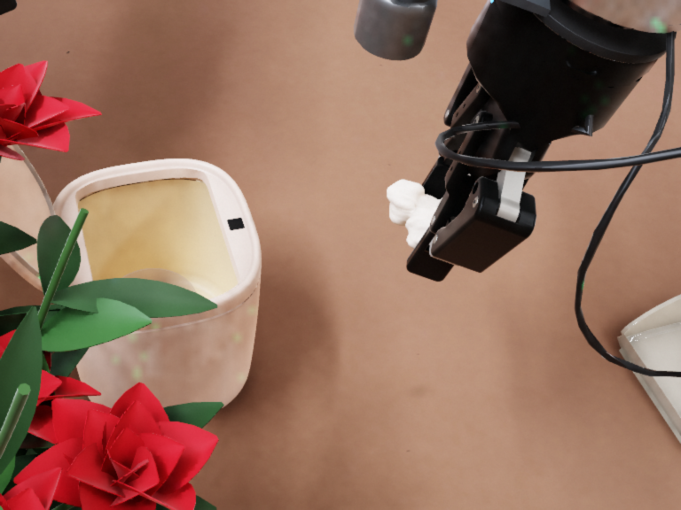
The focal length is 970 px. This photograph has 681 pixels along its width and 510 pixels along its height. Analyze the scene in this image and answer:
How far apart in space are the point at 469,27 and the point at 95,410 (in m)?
0.735

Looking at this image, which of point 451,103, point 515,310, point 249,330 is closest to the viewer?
point 451,103

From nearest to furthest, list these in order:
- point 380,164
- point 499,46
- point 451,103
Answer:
1. point 499,46
2. point 451,103
3. point 380,164

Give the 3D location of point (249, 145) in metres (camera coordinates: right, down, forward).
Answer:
(-0.079, -0.095, 0.842)

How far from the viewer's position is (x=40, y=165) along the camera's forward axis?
0.802 meters

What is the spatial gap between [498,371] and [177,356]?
0.250m

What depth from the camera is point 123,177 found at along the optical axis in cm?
63.4

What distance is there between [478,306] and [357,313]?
95 mm

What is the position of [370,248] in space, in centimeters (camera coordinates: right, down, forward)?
(2.4, -0.5, 78.1)

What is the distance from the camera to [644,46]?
39.3cm

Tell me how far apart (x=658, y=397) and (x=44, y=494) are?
521mm

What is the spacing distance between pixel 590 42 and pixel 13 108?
22.0 cm

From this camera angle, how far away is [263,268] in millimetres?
757

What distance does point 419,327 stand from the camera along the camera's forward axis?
0.736 m

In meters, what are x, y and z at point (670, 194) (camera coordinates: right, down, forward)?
(0.291, -0.054, 0.857)

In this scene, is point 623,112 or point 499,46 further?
point 623,112

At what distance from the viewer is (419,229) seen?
515 mm

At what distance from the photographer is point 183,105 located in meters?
0.865

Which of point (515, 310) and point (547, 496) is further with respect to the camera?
point (515, 310)

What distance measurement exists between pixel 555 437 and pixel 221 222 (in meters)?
0.281

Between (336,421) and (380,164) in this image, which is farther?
(380,164)

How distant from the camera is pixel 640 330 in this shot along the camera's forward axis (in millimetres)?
745

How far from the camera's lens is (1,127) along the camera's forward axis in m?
0.352
